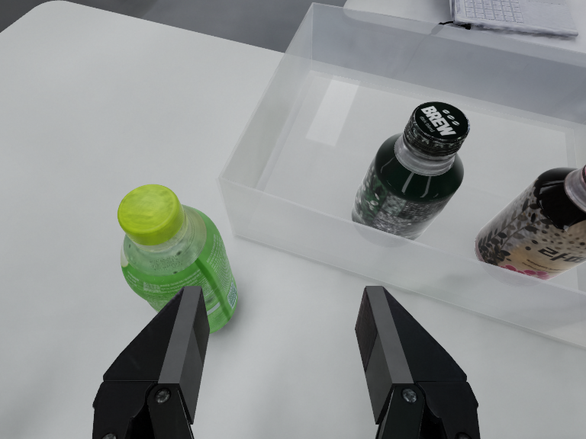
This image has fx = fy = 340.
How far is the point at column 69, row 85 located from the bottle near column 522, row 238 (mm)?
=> around 521 mm
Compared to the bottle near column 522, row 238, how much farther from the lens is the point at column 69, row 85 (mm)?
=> around 163 mm
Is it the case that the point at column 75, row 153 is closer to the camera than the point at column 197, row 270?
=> no
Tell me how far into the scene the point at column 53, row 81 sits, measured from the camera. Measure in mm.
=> around 429 mm
